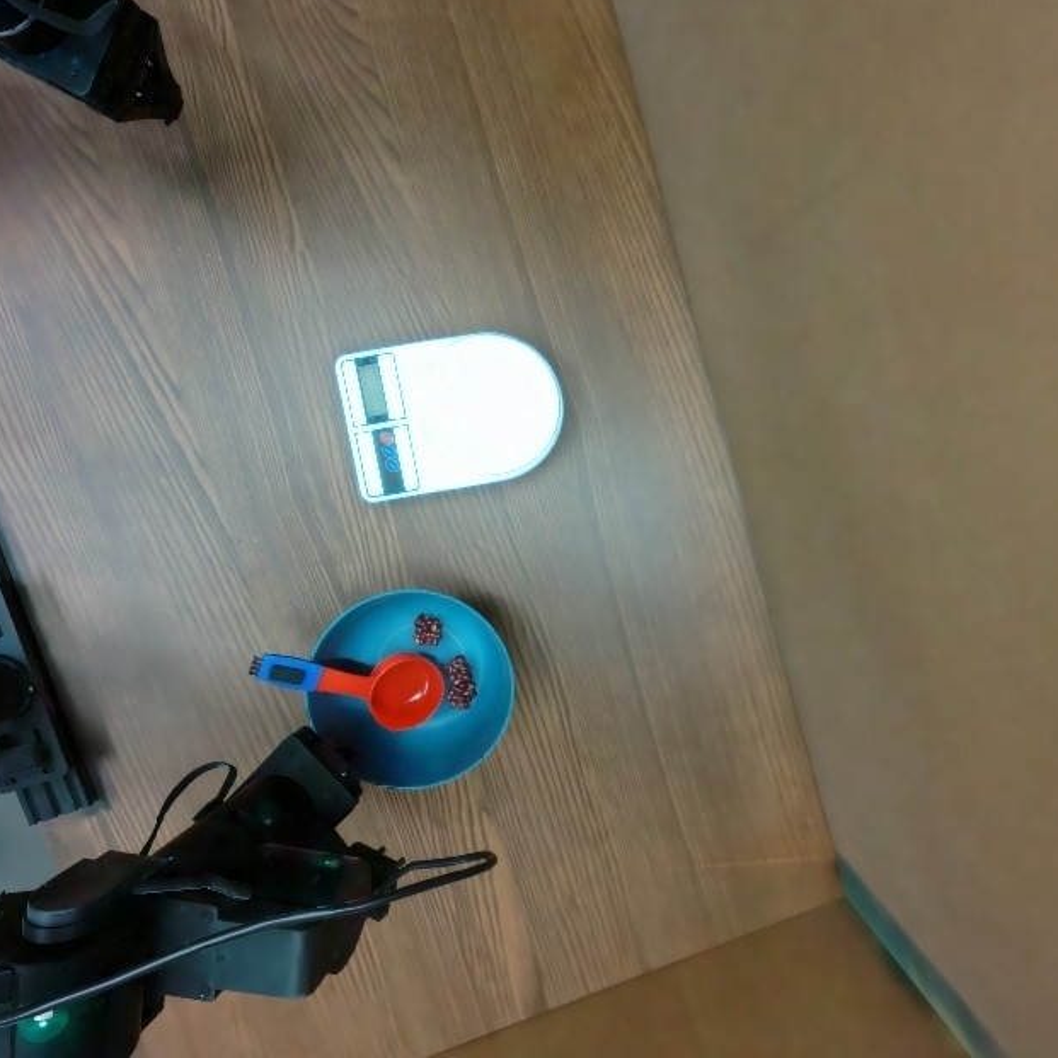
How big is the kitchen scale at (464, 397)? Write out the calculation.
Real size ≈ 22.3 cm
Edge pixels: (347, 430), (561, 394)
Size in pixels = √((561 − 347)² + (430 − 394)²) = 217 px
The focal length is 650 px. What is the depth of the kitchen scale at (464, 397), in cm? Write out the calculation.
Distance from the camera = focal length × real size ÷ size in pixels = 650 × 22.3 ÷ 217 = 66.8 cm
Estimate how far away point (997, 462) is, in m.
0.342
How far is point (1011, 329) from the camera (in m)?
0.308
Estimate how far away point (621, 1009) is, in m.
0.731
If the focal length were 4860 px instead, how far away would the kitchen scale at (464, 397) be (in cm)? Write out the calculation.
Distance from the camera = focal length × real size ÷ size in pixels = 4860 × 22.3 ÷ 217 = 499.4 cm
